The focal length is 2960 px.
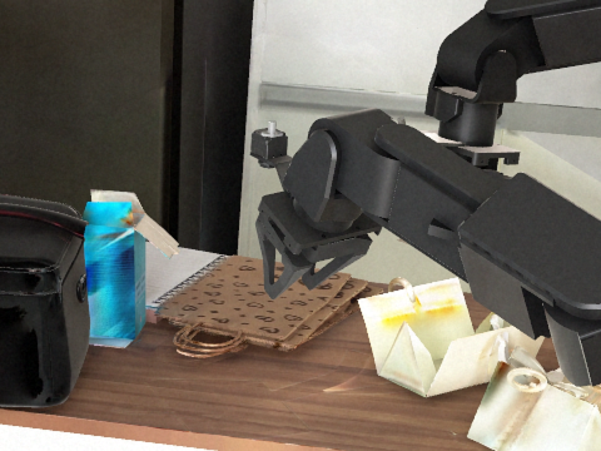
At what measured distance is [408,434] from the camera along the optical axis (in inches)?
108.41

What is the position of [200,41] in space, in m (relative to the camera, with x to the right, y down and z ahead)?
(-0.146, -0.269, 4.353)

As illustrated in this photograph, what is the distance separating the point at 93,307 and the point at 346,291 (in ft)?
0.922

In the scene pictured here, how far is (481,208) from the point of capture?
2452 mm

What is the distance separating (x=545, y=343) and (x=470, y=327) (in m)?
0.082

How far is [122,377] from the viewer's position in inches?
112.54

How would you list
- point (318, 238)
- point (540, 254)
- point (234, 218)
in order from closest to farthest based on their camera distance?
point (540, 254) < point (318, 238) < point (234, 218)

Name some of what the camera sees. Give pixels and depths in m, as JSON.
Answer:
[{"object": "brown paper bag", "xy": [331, 306], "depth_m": 3.026}]

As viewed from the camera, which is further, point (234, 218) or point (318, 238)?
point (234, 218)

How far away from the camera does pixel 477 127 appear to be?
9.759 ft

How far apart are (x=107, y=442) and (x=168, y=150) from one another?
1.542 m

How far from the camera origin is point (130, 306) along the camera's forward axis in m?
2.940

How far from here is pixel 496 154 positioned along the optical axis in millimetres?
2966

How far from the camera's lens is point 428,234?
99.37 inches

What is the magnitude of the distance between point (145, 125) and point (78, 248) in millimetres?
1398

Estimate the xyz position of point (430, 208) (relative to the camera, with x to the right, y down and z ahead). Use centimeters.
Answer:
(11.0, -1.4, 251.6)

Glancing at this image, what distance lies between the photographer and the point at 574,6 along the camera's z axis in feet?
9.702

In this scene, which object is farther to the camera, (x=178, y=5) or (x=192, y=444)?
(x=178, y=5)
